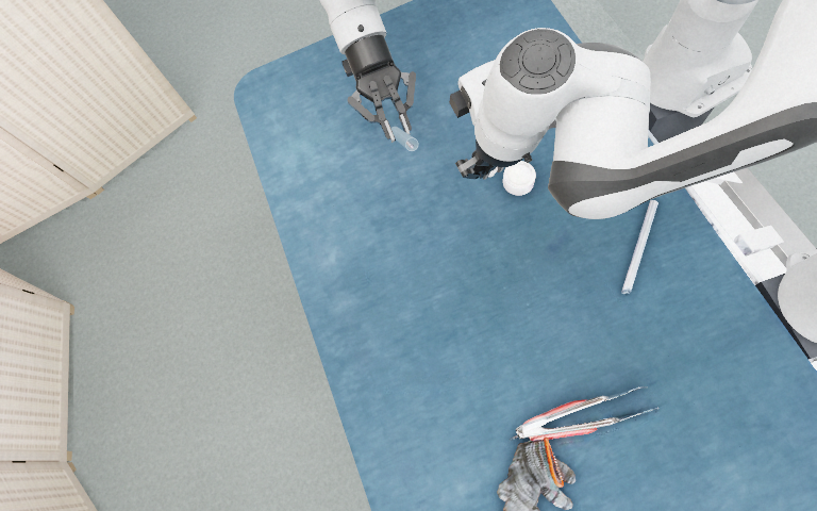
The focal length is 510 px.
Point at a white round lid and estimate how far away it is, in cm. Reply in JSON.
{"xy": [522, 175], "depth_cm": 95.5}
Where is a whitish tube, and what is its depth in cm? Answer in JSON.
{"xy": [633, 273], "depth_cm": 88.3}
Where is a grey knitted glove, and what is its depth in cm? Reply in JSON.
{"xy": [543, 468], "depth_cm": 78.1}
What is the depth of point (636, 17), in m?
2.01
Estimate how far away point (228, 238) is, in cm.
184.8
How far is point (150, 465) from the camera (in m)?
1.59
